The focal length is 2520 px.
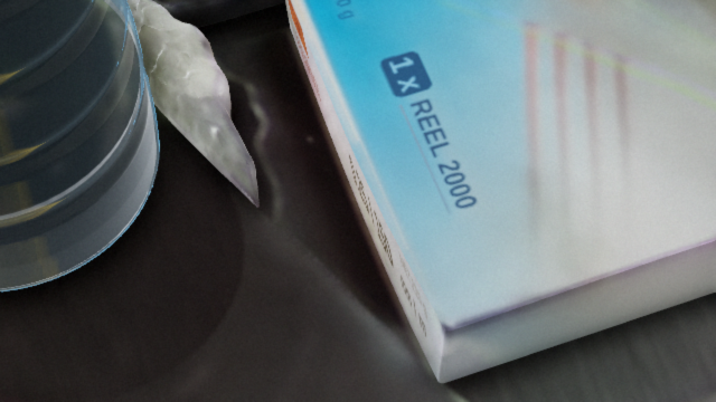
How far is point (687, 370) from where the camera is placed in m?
0.65

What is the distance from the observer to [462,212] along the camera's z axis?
2.137ft

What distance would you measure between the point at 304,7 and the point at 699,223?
12.9 cm

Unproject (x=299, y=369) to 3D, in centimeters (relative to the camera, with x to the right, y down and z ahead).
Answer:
(-1.5, 4.4, 65.6)

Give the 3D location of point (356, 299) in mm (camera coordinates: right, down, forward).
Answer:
(0, 26, 667)

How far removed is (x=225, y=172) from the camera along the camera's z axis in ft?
2.25

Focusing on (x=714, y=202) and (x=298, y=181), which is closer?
(x=714, y=202)

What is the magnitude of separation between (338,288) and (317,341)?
0.02m

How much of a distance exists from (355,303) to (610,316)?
68 millimetres

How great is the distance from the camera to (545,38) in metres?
0.68

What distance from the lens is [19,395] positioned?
2.154 feet

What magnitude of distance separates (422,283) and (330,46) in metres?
0.08

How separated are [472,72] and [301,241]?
6.5 cm

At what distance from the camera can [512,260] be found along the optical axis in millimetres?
642

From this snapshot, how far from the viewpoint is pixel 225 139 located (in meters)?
0.69

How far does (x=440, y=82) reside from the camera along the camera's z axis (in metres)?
0.68

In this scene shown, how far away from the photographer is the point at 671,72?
67.4cm

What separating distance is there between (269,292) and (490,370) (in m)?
0.06

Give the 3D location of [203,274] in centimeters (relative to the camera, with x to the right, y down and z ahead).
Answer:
(-4.2, 2.0, 67.5)
